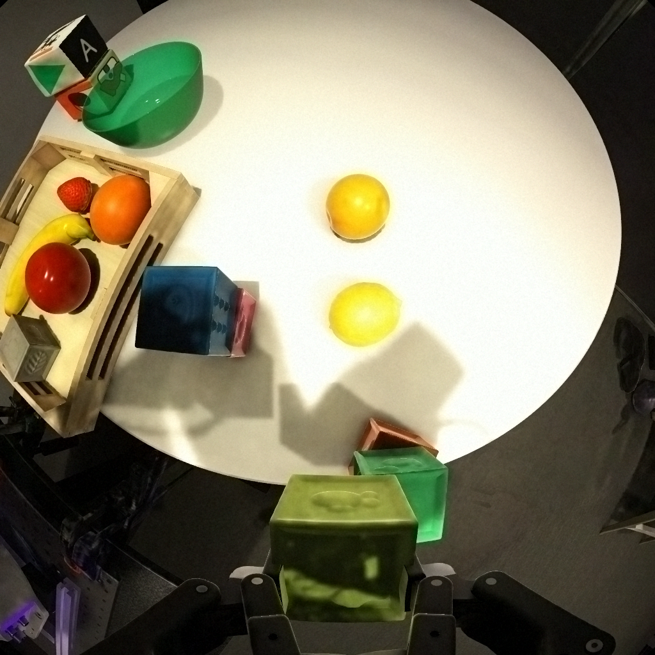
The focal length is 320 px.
Would you say the blue block near column 201, row 306 is less than 30 centimetres from the gripper's fingertips? (yes/no) -> Yes
What left/right and up/down correction puts the green bowl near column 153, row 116 dead ahead of the jaws? Round it. Reply in plain English. -> Move 18 centimetres left and 32 centimetres up.
State the distance between the gripper fingertips and the pink block near column 245, row 314. Round it. Reply in plain English. -> It's 20 centimetres.
The yellow fruit near column 348, row 197: still ahead of the fingertips after they advance 8.1 centimetres in the direction they face? (yes/no) -> Yes
What would it take, sideways and vertically, for the arm to point at the yellow fruit near column 348, row 197? Round it. Reply in plain English. -> Jog 1 centimetre right and 22 centimetres up.
